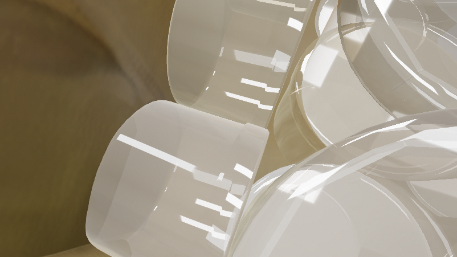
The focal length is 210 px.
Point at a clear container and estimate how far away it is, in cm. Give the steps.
Location: (241, 16)
Edges: (173, 8), (296, 49)
Size in the image = √((296 - 173)² + (49 - 8)²) = 130 px
Physical size ≈ 6.0 cm
Distance = focal length · physical size / size in the image = 210 · 6.0 / 130 = 9.7 cm
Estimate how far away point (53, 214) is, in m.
0.069
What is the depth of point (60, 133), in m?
0.063
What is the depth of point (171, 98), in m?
0.139
